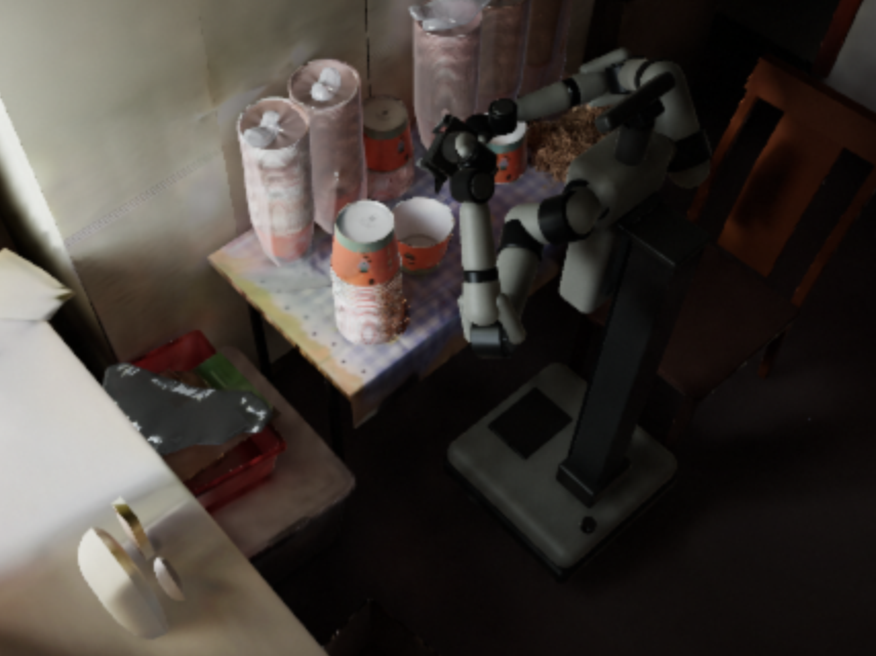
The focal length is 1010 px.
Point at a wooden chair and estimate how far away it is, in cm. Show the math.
Pixel: (807, 130)
Opposite edges: (675, 387), (842, 94)
Apparent span = sqrt((842 - 675)**2 + (387 - 94)**2) = 337 px
Actual span ~ 83.1 cm
Depth = focal length * actual span / apparent span = 1010 * 83.1 / 337 = 249.1 cm
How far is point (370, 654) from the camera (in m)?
2.75
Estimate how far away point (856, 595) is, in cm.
276.0
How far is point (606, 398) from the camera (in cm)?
239.1
